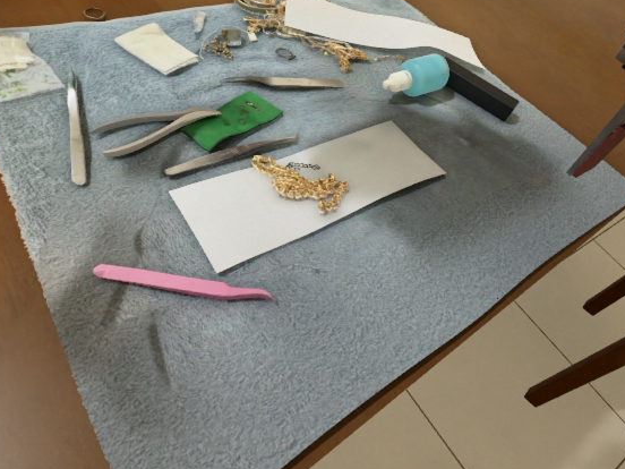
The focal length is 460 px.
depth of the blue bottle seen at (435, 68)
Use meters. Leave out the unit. 0.452
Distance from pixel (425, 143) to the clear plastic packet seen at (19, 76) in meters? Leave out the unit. 0.343
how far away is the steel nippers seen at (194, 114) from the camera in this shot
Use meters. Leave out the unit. 0.377
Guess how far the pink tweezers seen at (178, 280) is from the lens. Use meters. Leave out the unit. 0.292
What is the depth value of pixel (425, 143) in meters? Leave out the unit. 0.437
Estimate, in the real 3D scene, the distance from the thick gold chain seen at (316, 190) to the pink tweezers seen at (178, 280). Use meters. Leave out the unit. 0.129
